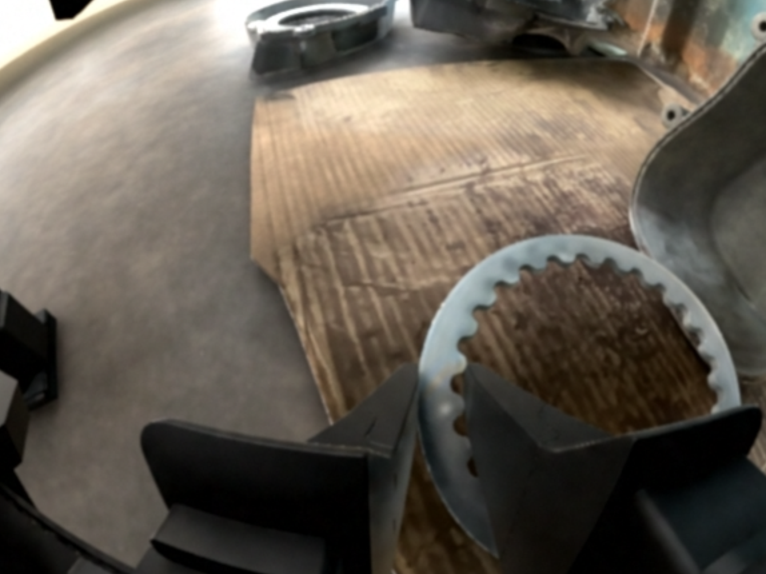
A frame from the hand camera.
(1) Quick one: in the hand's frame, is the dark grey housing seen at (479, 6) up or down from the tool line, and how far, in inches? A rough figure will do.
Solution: Shift 9 in up.
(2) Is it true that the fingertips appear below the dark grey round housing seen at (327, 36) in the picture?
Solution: Yes.
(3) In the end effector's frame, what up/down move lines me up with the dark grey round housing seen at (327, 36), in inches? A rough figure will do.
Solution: Shift 9 in up.
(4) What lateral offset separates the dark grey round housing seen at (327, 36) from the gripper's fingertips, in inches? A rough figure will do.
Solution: Estimate: 4 in to the left.
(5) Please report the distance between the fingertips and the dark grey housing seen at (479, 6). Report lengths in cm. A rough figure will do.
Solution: Looks like 33 cm.
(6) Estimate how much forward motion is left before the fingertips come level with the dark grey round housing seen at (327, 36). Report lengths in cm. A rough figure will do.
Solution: 27 cm along the approach axis.
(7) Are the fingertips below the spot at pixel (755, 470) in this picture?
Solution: No.
